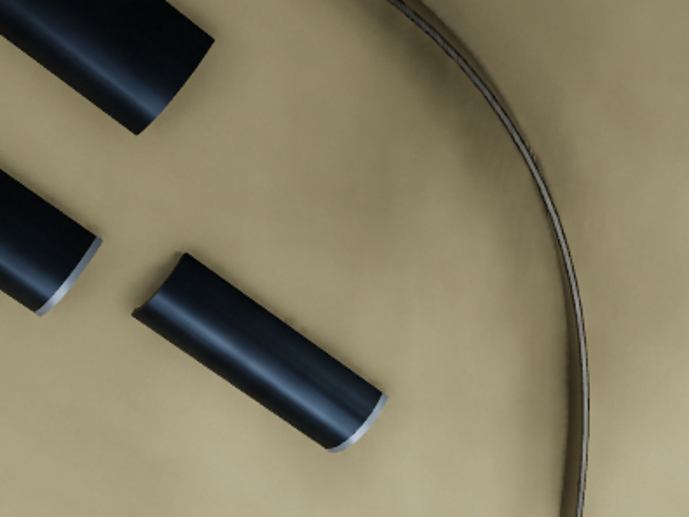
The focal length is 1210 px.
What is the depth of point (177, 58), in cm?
9.7
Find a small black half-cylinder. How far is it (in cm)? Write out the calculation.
Pixel: (222, 344)
Opposite edges: (160, 285), (367, 429)
Apparent size = sqrt((367 - 160)^2 + (429 - 285)^2) = 252 px
Physical size ≈ 2.4 cm
Depth = focal length * physical size / apparent size = 1210 * 2.4 / 252 = 11.5 cm
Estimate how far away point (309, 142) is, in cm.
10.3
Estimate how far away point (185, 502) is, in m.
0.122
